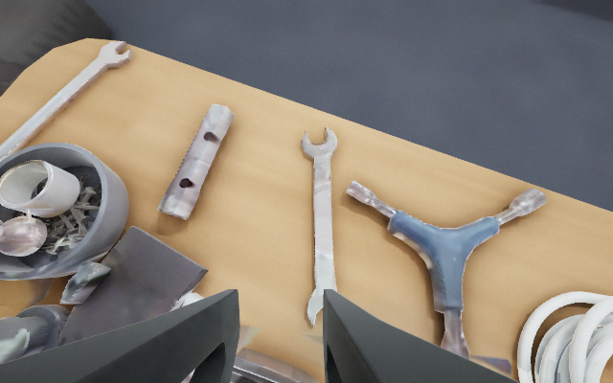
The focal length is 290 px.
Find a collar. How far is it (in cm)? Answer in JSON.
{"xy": [21, 177], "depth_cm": 16.0}
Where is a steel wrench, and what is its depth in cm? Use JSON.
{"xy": [322, 176], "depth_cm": 18.1}
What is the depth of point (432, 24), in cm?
53.4
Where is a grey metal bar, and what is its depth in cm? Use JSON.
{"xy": [203, 146], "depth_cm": 17.3}
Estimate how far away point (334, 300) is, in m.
0.064
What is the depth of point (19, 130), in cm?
19.2
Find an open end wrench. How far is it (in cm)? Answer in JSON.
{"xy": [51, 107], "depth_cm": 19.8}
